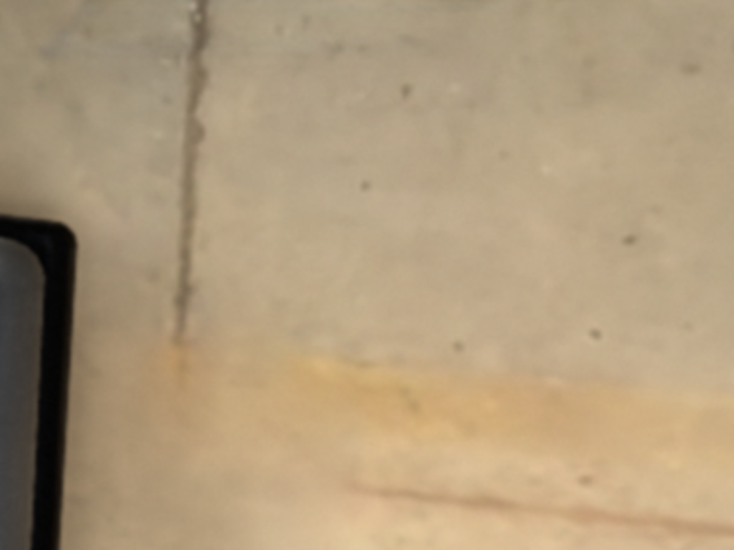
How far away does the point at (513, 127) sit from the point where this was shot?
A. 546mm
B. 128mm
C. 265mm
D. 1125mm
D
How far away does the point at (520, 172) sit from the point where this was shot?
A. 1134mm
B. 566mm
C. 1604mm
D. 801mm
A
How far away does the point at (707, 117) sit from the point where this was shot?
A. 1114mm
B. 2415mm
A
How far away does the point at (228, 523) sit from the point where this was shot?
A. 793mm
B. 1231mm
B
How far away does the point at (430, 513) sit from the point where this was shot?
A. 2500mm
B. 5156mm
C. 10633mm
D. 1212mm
D
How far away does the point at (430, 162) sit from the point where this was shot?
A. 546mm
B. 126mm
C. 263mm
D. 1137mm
D
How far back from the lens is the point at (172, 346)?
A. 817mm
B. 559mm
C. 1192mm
C
